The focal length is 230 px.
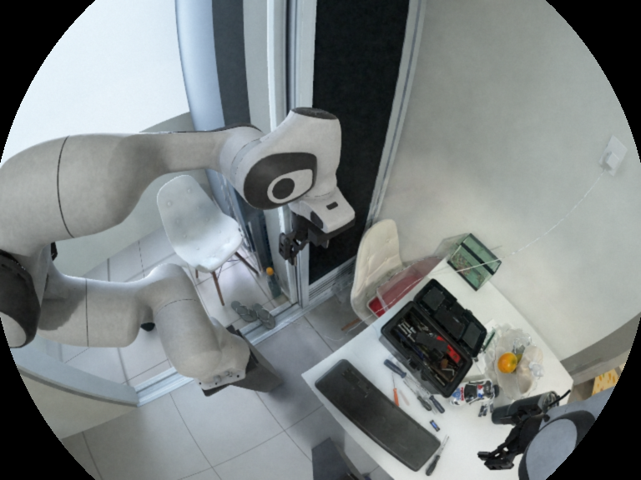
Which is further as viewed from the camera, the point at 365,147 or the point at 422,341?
the point at 365,147

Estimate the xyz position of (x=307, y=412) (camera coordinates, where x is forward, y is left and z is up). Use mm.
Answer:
(1120, 80, -1064)

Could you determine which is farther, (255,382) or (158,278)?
(255,382)

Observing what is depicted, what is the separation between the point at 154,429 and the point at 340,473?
1.387m

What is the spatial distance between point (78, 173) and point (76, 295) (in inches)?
7.86

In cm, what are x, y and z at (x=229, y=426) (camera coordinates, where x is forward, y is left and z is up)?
(100.2, 57.2, -116.8)

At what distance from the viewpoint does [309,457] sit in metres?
0.917

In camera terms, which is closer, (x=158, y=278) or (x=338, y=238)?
(x=158, y=278)

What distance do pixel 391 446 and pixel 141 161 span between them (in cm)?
83.2

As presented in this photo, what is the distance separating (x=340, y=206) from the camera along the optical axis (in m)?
0.377

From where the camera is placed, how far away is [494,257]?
2.549 ft

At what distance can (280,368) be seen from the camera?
1.299 m

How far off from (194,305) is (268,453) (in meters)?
1.298

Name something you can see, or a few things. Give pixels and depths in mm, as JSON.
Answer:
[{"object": "black toolbox lid", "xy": [476, 333], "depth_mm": 633}, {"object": "black keyboard", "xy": [382, 420], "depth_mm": 500}, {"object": "grey flip flop", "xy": [268, 319], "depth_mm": 1507}, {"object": "white toy car", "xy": [482, 394], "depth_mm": 493}, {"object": "small glass fish tank", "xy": [476, 251], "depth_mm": 855}]

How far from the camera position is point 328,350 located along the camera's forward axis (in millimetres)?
1401

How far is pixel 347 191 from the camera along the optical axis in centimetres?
100.4

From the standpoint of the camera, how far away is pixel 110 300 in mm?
225

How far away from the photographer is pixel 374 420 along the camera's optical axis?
1.644 ft
